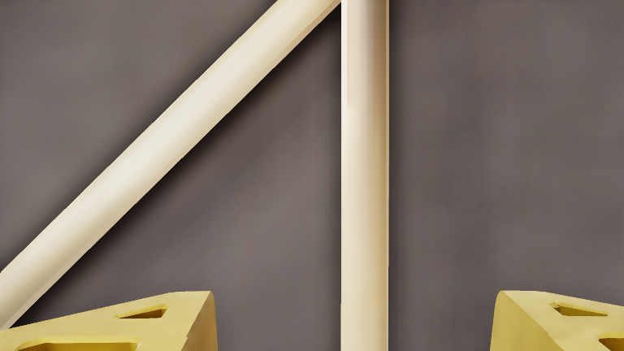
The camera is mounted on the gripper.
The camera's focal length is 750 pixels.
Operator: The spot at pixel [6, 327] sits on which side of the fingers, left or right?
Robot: left
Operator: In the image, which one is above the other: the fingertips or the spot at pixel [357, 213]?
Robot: the spot at pixel [357, 213]
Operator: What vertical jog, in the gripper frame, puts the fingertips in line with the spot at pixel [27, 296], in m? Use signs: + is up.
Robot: -0.017
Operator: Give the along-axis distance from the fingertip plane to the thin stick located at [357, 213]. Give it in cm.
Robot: 2.9
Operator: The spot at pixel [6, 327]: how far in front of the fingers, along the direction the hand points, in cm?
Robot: 2.8
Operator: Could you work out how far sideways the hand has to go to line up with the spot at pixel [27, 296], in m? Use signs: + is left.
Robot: 0.054
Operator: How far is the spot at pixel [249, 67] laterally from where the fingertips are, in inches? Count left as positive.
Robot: 0.6
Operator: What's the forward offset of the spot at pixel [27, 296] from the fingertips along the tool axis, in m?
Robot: 0.029
